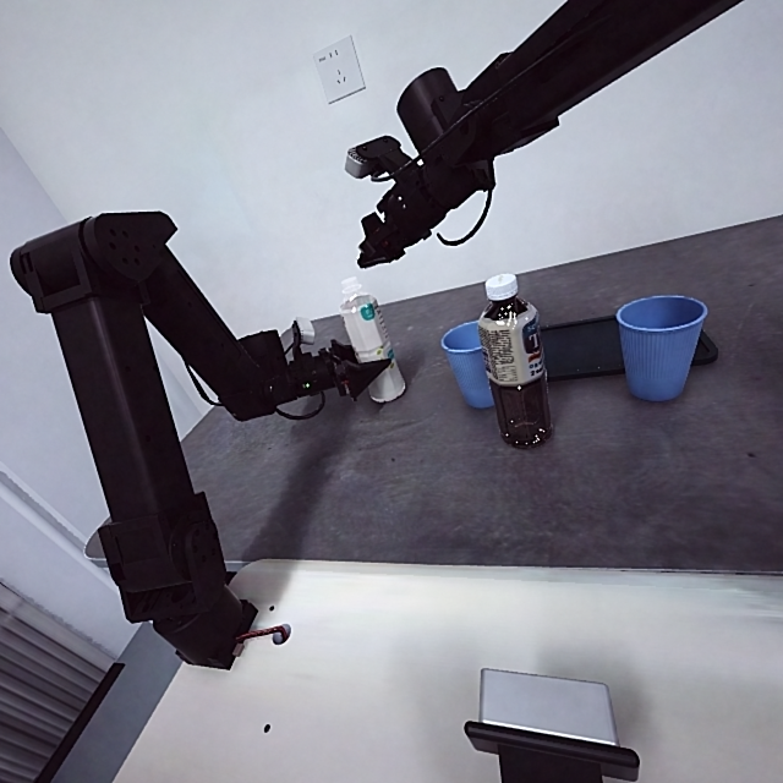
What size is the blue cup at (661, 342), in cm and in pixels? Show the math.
True span ≈ 12.5 cm
Opposite edges: (661, 296), (661, 400)
Apparent span = 400 - 296 = 104 px
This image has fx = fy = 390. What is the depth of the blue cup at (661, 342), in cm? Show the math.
Depth = focal length × true span / apparent span = 390 × 12.5 / 104 = 46.9 cm
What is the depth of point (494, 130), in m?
0.324
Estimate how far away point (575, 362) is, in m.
0.577
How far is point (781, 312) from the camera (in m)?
0.534
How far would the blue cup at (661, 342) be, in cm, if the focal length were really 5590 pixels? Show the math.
Depth = focal length × true span / apparent span = 5590 × 12.5 / 104 = 671.9 cm
